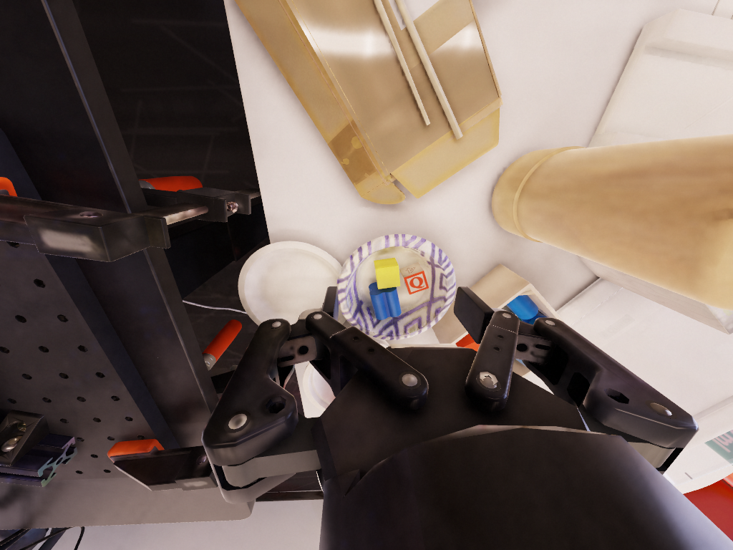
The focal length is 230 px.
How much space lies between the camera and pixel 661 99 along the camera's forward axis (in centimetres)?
23.7

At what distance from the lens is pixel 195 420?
0.705ft

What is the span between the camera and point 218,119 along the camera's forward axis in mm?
853

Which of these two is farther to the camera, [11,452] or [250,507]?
[250,507]

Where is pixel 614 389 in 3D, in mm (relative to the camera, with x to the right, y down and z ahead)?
(82, 38, 76)

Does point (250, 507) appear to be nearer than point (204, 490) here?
No

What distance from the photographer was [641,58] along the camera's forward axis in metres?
0.22

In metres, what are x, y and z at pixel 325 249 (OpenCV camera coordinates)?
(-0.054, -0.033, 0.300)

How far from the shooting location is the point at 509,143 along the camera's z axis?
0.26 metres

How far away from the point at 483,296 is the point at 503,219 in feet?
0.33

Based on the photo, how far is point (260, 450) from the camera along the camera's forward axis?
2.48 inches

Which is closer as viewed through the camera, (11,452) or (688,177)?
(688,177)

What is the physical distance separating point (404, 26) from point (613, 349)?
0.46 metres

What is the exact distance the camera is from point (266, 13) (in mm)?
180

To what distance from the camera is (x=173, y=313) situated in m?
0.17

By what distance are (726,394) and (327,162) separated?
1.816 ft

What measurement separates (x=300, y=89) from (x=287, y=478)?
0.27 metres

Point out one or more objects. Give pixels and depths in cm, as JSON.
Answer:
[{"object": "yellow block", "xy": [389, 273], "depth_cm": 28.3}, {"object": "cardboard package", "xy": [336, 55], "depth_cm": 18.3}, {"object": "blue block", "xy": [391, 305], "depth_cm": 29.6}, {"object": "chopstick", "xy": [447, 107], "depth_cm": 19.8}, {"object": "tan water bottle", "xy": [591, 203], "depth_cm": 16.3}]
